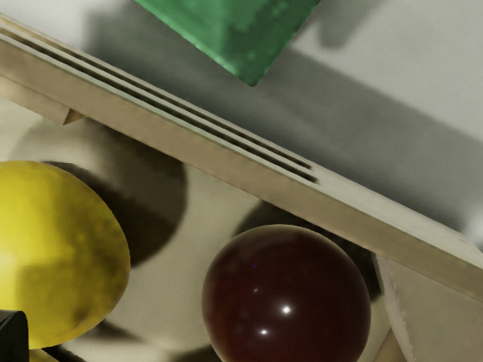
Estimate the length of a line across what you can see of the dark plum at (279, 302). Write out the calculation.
True size ~ 5.2 cm
Opposite edges: (200, 302), (369, 302)
Apparent size = 369 - 200 = 169 px
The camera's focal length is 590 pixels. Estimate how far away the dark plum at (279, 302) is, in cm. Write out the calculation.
Depth = focal length * true size / apparent size = 590 * 5.2 / 169 = 18.2 cm
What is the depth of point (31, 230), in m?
0.16
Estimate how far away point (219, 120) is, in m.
0.20
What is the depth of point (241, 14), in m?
0.15
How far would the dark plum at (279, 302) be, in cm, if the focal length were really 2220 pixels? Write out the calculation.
Depth = focal length * true size / apparent size = 2220 * 5.2 / 169 = 68.3 cm
